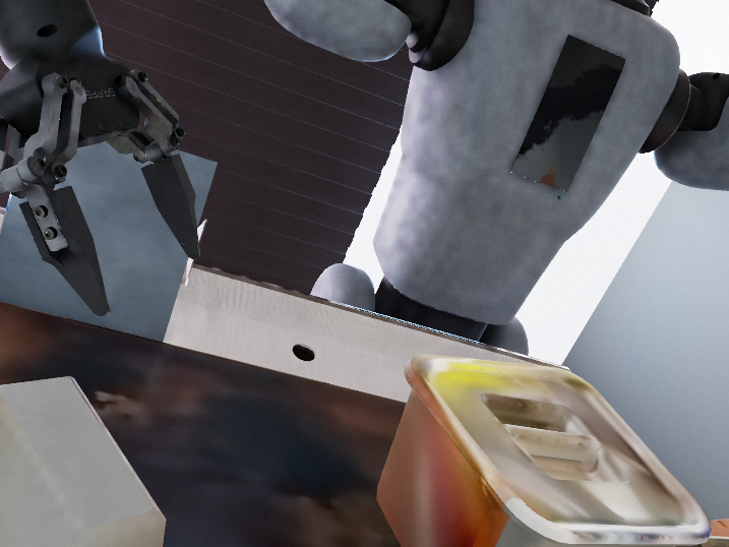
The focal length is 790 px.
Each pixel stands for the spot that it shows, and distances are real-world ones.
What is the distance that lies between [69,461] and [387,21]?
1.736 ft

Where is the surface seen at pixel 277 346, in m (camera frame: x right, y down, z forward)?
(-0.077, 0.064, 0.687)

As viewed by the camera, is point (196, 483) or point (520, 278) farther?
point (520, 278)

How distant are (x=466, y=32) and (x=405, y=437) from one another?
1.457 feet

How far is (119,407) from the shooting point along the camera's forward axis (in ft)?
1.769

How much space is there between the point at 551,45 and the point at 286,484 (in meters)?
0.500

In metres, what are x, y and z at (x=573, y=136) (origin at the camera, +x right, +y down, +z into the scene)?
(0.214, -0.140, 0.808)

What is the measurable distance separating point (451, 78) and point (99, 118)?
1.606ft

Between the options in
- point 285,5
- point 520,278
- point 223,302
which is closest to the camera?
point 223,302

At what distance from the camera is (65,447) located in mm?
394

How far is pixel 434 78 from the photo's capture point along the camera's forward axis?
825 millimetres

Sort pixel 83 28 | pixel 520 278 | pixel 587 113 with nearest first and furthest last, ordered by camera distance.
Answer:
pixel 83 28 < pixel 587 113 < pixel 520 278

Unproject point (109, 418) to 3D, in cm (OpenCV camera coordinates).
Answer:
(-17.1, 9.7, 52.5)

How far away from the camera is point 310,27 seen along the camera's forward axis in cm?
76.2

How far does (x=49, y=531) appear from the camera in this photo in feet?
1.196

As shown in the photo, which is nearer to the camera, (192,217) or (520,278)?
(192,217)

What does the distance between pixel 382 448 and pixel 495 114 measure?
366 millimetres

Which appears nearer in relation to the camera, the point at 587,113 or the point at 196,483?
the point at 196,483

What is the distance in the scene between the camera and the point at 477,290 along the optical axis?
0.894 meters

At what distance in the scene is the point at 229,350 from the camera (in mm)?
658

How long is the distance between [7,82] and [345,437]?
0.365 m

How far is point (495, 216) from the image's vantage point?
2.763 ft

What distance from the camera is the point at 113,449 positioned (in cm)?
40.6
